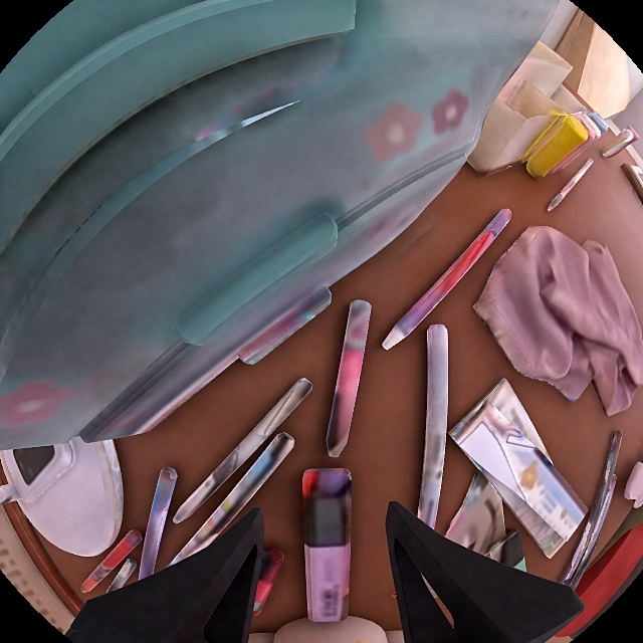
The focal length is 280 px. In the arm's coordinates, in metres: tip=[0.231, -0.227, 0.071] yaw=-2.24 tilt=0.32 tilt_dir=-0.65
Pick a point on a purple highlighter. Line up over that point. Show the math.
Purple highlighter: at (325, 529)
Where the gripper would land: (324, 486)
Error right in the image ≈ 0.000 m
Error up in the image ≈ -0.026 m
Image right, in the arm's axes = (cos(yaw), sin(yaw)) = (cos(-2.24), sin(-2.24)) = (-0.620, -0.784)
Image up, in the arm's axes = (-sin(yaw), cos(yaw)) = (0.784, -0.620)
Move = error right × image right + error up × image up = 0.000 × (-0.620, -0.784) + (-0.026) × (0.784, -0.620) = (-0.020, 0.016) m
Goal = tip + move = (0.231, -0.227) + (-0.020, 0.016) = (0.211, -0.211) m
Length of the move = √((-0.020)² + 0.016²) = 0.026 m
Lined up already (within 0.02 m)? 0.026 ≥ 0.02, so no
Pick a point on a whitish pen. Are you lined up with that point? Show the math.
Whitish pen: at (440, 349)
Where the gripper would land: (324, 486)
Error right in the image ≈ 0.060 m
Error up in the image ≈ 0.068 m
Image right, in the arm's axes = (cos(yaw), sin(yaw)) = (cos(-2.24), sin(-2.24)) = (-0.620, -0.784)
Image up, in the arm's axes = (-sin(yaw), cos(yaw)) = (0.784, -0.620)
Move = error right × image right + error up × image up = 0.060 × (-0.620, -0.784) + 0.068 × (0.784, -0.620) = (0.016, -0.089) m
Goal = tip + move = (0.231, -0.227) + (0.016, -0.089) = (0.247, -0.316) m
Length of the move = √(0.016² + (-0.089)²) = 0.090 m
Lined up (within 0.02 m)? 0.090 ≥ 0.02, so no
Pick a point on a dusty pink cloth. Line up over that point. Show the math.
Dusty pink cloth: at (545, 333)
Where the gripper would land: (324, 486)
Error right in the image ≈ 0.137 m
Error up in the image ≈ 0.075 m
Image right, in the arm's axes = (cos(yaw), sin(yaw)) = (cos(-2.24), sin(-2.24)) = (-0.620, -0.784)
Image up, in the arm's axes = (-sin(yaw), cos(yaw)) = (0.784, -0.620)
Move = error right × image right + error up × image up = 0.137 × (-0.620, -0.784) + 0.075 × (0.784, -0.620) = (-0.026, -0.154) m
Goal = tip + move = (0.231, -0.227) + (-0.026, -0.154) = (0.205, -0.381) m
Length of the move = √((-0.026)² + (-0.154)²) = 0.156 m
Lined up already (within 0.02 m)? 0.156 ≥ 0.02, so no
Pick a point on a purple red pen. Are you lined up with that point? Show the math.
Purple red pen: at (439, 294)
Where the gripper would land: (324, 486)
Error right in the image ≈ 0.063 m
Error up in the image ≈ 0.098 m
Image right, in the arm's axes = (cos(yaw), sin(yaw)) = (cos(-2.24), sin(-2.24)) = (-0.620, -0.784)
Image up, in the arm's axes = (-sin(yaw), cos(yaw)) = (0.784, -0.620)
Move = error right × image right + error up × image up = 0.063 × (-0.620, -0.784) + 0.098 × (0.784, -0.620) = (0.038, -0.110) m
Goal = tip + move = (0.231, -0.227) + (0.038, -0.110) = (0.269, -0.337) m
Length of the move = √(0.038² + (-0.110)²) = 0.116 m
Lined up (within 0.02 m)? 0.116 ≥ 0.02, so no
